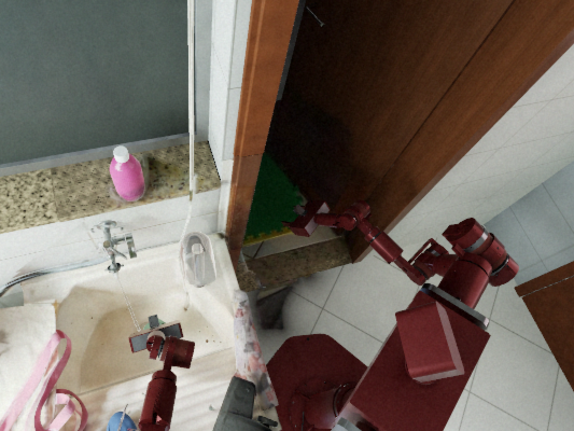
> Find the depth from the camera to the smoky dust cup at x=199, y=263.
1.14 m.
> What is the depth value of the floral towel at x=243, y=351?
1.24 m.
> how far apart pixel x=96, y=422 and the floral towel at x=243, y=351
0.43 m.
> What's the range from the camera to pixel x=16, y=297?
1.33 m.
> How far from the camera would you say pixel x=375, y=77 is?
1.60 m.
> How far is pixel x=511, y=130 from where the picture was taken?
1.45 m.
